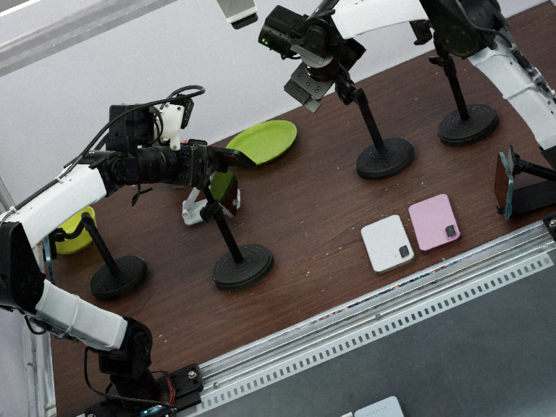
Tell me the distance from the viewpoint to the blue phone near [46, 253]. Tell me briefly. About 9.5 ft from the camera.
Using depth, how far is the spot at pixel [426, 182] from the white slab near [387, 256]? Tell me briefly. Roughly 0.7 ft in a straight line.
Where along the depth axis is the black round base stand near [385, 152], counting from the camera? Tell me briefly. Depth: 9.9 ft.
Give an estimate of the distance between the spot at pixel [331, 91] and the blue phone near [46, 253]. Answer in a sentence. My estimate is 2.5 ft.
